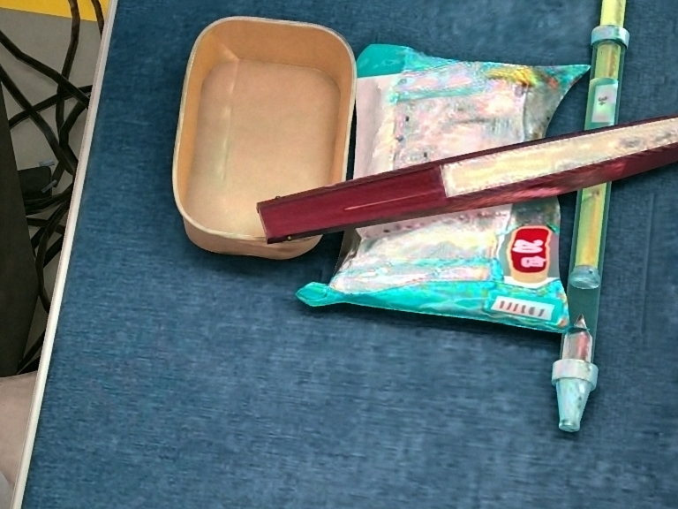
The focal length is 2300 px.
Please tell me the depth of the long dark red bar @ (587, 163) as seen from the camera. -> 5.2 feet
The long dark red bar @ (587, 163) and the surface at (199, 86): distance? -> 0.9 feet
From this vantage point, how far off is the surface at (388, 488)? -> 5.0 feet
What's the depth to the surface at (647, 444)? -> 5.1 feet
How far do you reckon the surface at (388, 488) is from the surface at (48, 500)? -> 0.7 feet
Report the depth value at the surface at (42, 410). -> 5.1 feet
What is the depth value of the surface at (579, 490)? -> 5.1 feet
